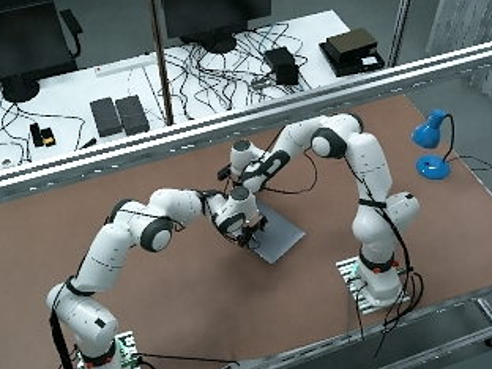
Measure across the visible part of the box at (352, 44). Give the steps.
Real span ≈ 25.4 cm
Edge pixels: (328, 52), (374, 38)
Span in pixels = sqrt((374 - 328)^2 + (52 - 38)^2) = 48 px
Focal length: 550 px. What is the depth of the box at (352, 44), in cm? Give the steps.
Distance = focal length * real span / span in pixels = 550 * 25.4 / 48 = 291.0 cm
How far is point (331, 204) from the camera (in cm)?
237.1
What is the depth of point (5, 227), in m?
2.350
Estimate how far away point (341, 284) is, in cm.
212.1
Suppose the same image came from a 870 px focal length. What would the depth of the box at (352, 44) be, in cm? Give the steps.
Distance = focal length * real span / span in pixels = 870 * 25.4 / 48 = 460.4 cm
